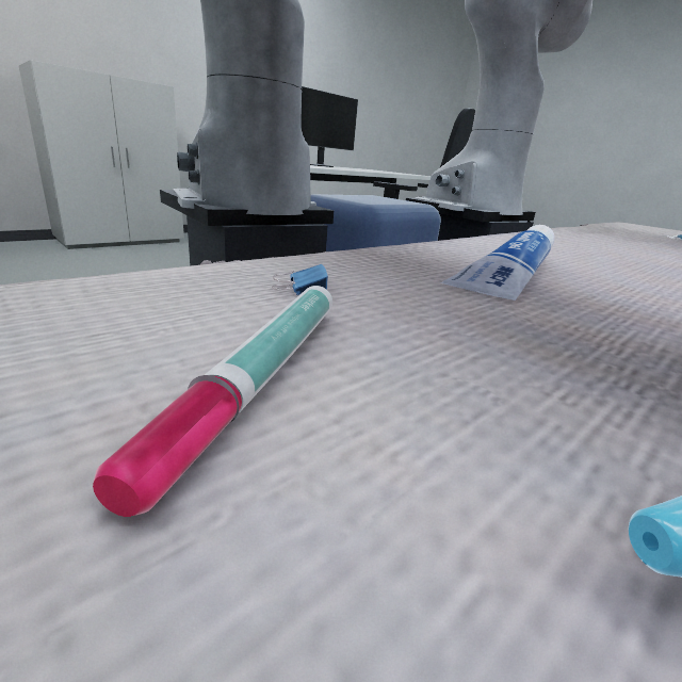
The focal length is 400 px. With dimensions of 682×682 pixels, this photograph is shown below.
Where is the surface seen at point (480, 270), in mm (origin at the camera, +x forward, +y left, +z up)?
(316, -109, 55)

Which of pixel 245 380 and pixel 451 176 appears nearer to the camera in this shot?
pixel 245 380

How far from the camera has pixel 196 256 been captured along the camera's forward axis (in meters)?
0.553

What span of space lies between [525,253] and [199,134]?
372 mm

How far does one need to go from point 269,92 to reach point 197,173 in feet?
0.428

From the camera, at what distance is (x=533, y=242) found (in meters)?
0.367

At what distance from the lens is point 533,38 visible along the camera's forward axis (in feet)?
2.123

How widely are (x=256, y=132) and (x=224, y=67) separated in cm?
6.9

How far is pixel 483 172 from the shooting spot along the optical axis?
739 millimetres

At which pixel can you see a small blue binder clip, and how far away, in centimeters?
(317, 276), 25.6 centimeters

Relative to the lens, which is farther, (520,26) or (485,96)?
(485,96)

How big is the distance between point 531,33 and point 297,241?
1.718ft

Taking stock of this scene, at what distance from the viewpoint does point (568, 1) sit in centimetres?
64.9

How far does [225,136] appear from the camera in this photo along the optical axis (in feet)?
1.490

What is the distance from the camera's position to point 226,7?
1.341 ft

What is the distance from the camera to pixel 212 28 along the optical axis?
0.424 meters

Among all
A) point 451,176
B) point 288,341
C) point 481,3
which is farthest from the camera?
point 451,176

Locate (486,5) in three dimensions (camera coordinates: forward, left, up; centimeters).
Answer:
(62.3, -22.4, 51.6)
